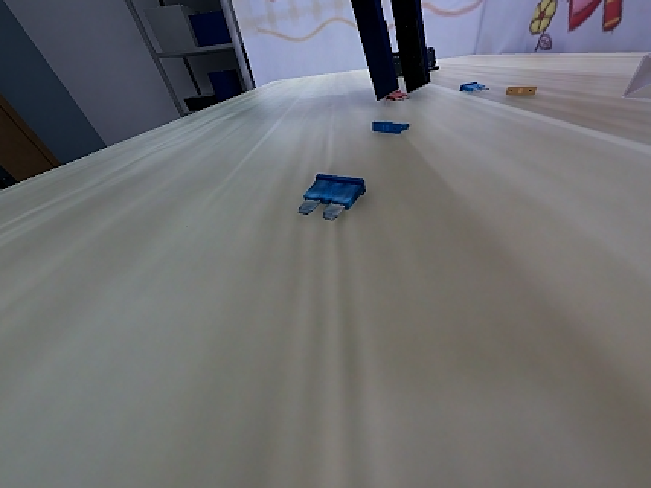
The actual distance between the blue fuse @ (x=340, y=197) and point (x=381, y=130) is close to 3 in.
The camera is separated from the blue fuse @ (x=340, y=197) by 3 in.
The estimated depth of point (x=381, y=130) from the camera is 5 in.
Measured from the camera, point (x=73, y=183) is 5 in away.
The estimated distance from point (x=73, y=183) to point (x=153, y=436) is 6 in.
